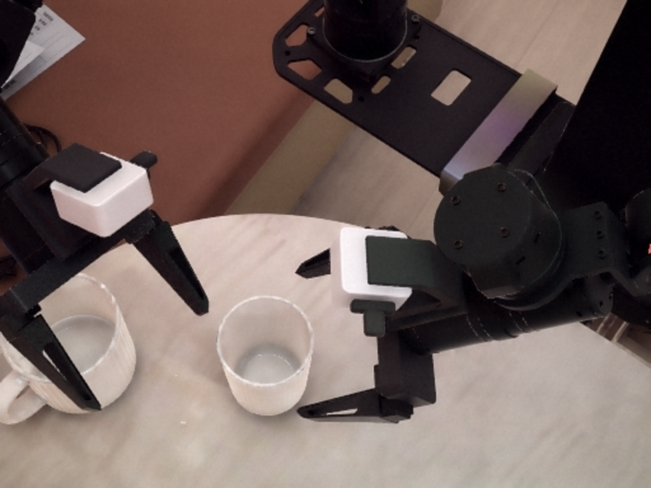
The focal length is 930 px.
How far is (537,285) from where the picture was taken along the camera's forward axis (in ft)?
1.677

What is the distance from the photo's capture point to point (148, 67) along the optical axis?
127.4 centimetres

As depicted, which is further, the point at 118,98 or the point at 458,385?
the point at 118,98

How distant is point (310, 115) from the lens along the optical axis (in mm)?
1529

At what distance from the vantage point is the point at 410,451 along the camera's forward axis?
76.5cm

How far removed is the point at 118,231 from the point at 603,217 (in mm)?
303

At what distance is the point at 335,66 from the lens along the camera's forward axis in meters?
1.003

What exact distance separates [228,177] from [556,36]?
3.207ft

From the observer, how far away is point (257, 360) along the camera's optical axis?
79.0cm

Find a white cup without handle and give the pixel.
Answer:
(249,353)

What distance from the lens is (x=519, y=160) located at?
935mm

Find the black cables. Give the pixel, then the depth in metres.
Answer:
[56, 140], 1.210 metres

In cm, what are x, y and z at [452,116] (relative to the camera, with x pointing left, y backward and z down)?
(-13.2, -96.9, -13.3)

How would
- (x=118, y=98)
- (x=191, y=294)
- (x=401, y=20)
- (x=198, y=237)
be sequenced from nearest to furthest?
(x=191, y=294)
(x=198, y=237)
(x=401, y=20)
(x=118, y=98)

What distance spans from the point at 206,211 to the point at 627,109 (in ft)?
2.027

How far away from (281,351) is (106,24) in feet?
2.308

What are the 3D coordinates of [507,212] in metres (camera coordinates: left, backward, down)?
(-0.095, -0.486, -0.016)

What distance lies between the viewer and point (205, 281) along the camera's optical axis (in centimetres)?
82.7

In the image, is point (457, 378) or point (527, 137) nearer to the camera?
point (457, 378)
